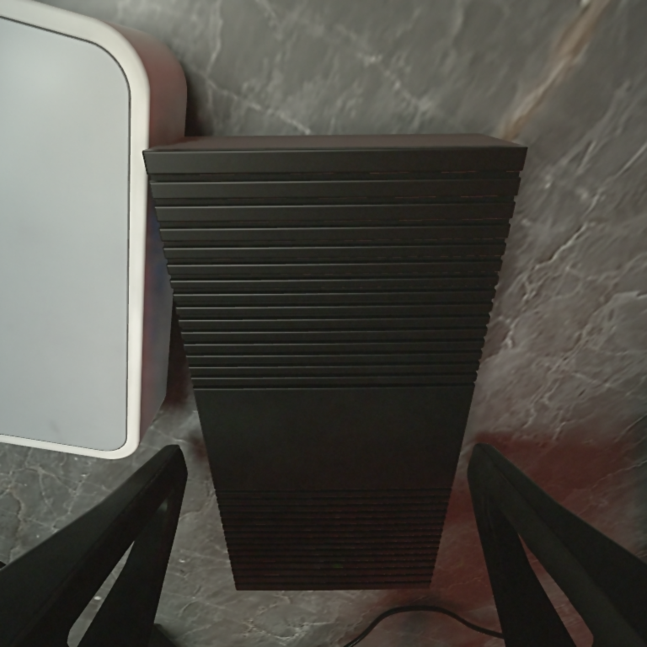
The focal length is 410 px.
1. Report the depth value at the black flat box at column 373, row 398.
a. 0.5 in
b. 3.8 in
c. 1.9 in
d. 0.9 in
b
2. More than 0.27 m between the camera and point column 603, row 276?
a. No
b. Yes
a
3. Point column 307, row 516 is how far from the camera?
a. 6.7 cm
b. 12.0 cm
b
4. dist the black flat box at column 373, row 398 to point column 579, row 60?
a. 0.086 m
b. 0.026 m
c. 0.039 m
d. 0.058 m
a
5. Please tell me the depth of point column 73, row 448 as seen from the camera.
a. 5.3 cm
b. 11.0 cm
b
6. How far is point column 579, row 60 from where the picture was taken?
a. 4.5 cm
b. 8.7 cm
b
